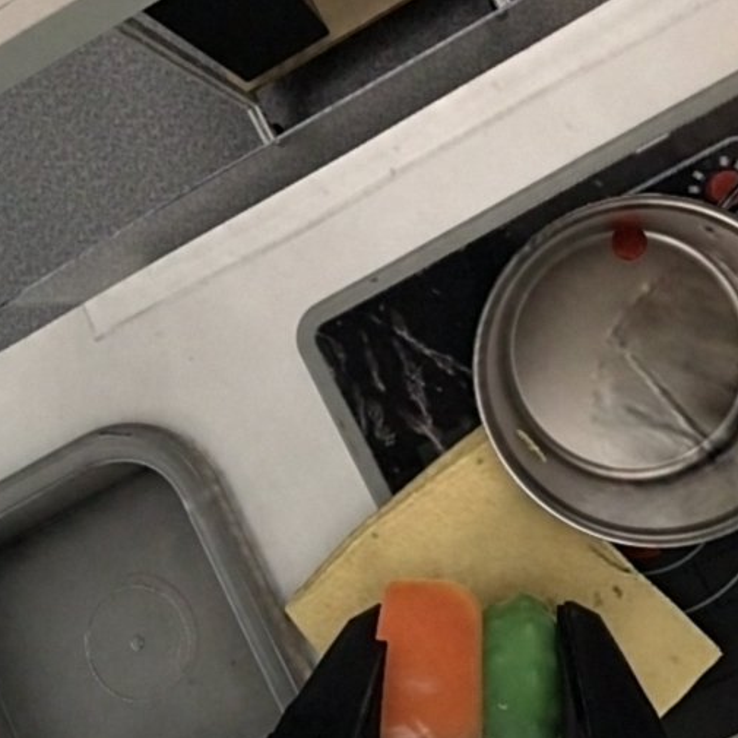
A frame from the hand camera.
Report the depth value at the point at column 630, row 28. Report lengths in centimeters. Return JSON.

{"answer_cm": 12.3}

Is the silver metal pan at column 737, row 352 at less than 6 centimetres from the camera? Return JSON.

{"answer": false}

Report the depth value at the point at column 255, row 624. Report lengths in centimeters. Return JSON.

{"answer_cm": 20.8}

